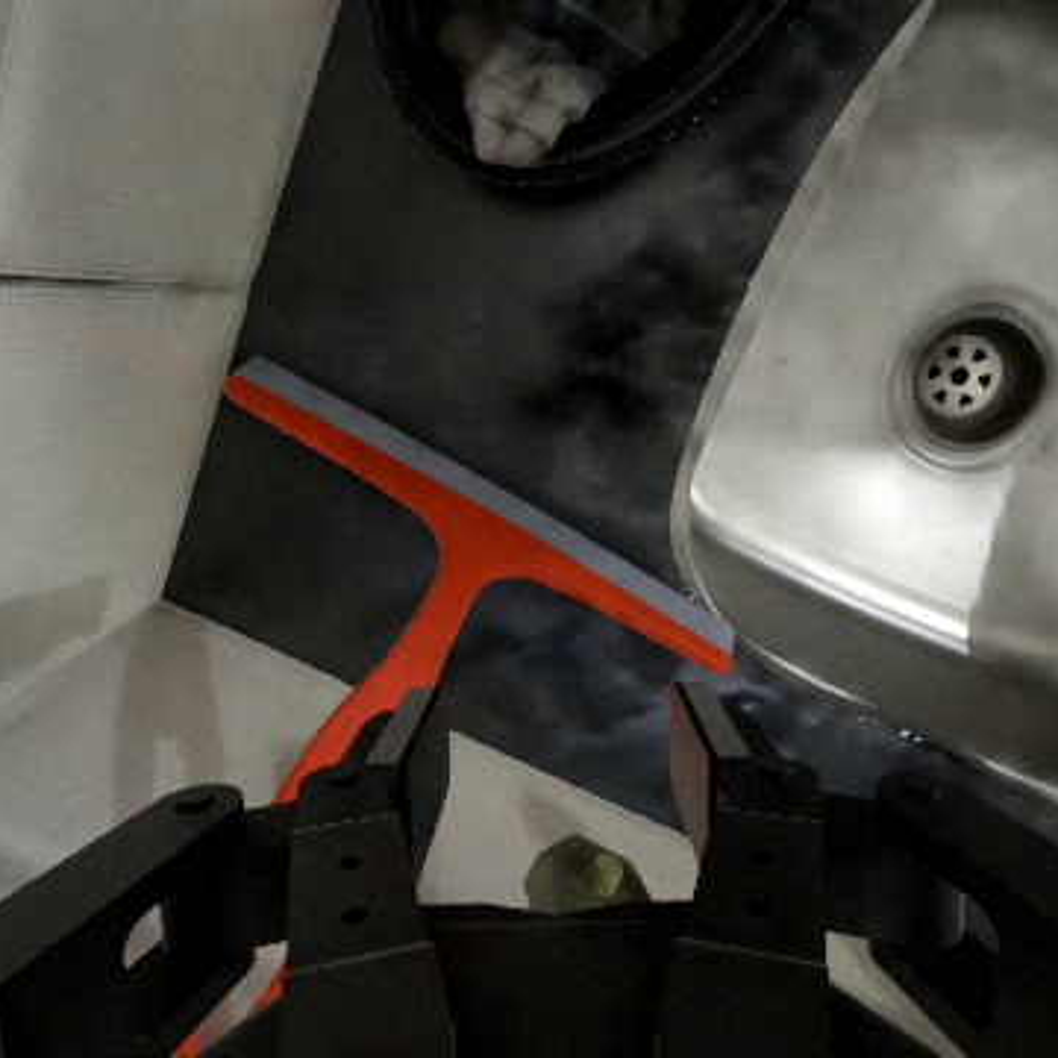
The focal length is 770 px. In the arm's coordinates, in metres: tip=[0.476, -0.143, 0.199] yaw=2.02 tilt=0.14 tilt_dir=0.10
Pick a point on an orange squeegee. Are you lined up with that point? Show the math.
Orange squeegee: at (474, 521)
Going straight down, the gripper lands at: (579, 496)
Offset right in the image ≈ -0.042 m
Offset up in the image ≈ -0.002 m
Image right, in the arm's axes = (cos(yaw), sin(yaw)) = (cos(2.02), sin(2.02)) = (-0.434, 0.901)
Image up, in the arm's axes = (-sin(yaw), cos(yaw)) = (-0.901, -0.434)
Move = offset right * image right + offset up * image up = -0.042 * (-0.434, 0.901) + (-0.002) * (-0.901, -0.434) = (0.020, -0.037) m
Goal = tip + move = (0.476, -0.143) + (0.020, -0.037) = (0.496, -0.180) m
Distance to move = sqrt(0.020^2 + (-0.037)^2) = 0.042 m
Lined up (within 0.02 m)? 0.042 >= 0.02, so no
